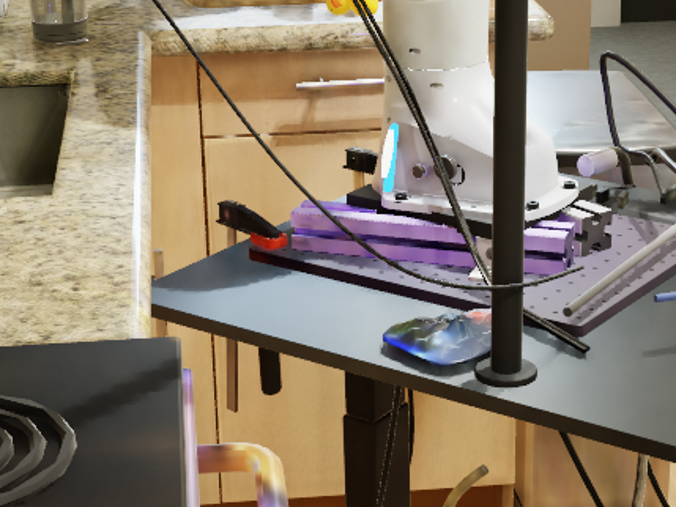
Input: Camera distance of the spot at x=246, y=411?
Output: 8.5 feet
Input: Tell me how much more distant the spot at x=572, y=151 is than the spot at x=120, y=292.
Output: 3.6 feet
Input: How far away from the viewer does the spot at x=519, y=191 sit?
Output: 4.7 feet
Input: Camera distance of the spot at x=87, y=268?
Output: 4.8 feet
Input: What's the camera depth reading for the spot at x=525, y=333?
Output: 5.3 feet
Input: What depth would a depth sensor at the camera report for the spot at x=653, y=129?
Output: 8.4 feet
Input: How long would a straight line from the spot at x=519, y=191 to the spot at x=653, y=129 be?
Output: 3.9 feet
